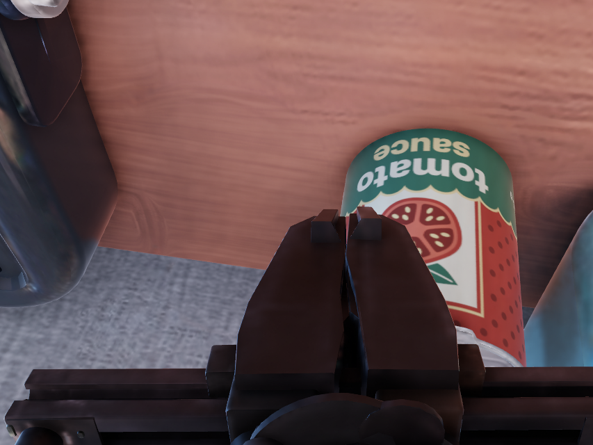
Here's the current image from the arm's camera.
right shift needed to reach the spot at (575, 267)? Return a boolean.
Answer:
true
In the end effector's frame, what displacement reaches the spot at (477, 271)? A rough figure will do.
Answer:
4 cm to the right; 3 cm down; 4 cm forward
Does the spot at (30, 145) lie on the left-hand or right-hand side of the gripper?
Answer:
left
Compute the distance along the gripper's forward axis from the finger tips to the spot at (30, 145). A rough figure will do.
Answer:
approx. 6 cm
Robot, how far up or down in your own frame do you need to shift to line up with the spot at (575, 267)? A rough figure will do.
Answer:
4 cm down
Along the approach axis, how far is the spot at (575, 267) ahead of the jaws? A rough figure will do.
Answer:
approx. 6 cm
